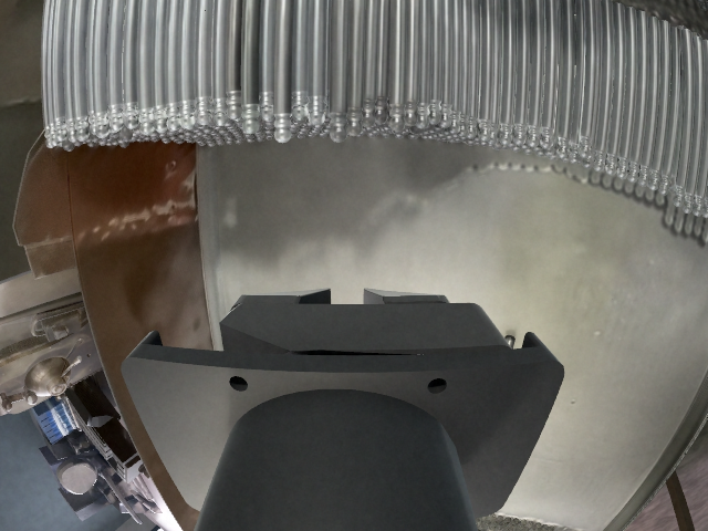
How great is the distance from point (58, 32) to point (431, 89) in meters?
0.246

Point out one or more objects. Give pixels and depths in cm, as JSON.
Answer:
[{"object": "metallic rod", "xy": [250, 82], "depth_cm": 14.9}]

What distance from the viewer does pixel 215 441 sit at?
70 millimetres

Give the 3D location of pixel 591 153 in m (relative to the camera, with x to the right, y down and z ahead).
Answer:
(0.172, -0.081, 0.194)

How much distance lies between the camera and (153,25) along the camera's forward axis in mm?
134

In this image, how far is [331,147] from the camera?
0.288m

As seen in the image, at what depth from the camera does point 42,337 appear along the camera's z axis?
1.749 ft

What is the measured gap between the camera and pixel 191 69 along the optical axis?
0.479 feet

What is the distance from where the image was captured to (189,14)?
0.133 metres

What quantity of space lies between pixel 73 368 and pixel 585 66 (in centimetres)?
113.1

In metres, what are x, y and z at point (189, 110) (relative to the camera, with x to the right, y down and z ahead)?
(-0.088, -0.083, 0.153)

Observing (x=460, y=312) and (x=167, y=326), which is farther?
(x=167, y=326)

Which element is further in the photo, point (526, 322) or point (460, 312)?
point (526, 322)

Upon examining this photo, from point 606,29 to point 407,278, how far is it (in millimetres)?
273

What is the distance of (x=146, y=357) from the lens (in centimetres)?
6.2

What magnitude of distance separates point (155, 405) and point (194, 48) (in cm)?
17.4

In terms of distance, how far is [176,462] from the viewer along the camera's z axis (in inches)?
2.91

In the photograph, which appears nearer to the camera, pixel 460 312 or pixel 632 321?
pixel 460 312
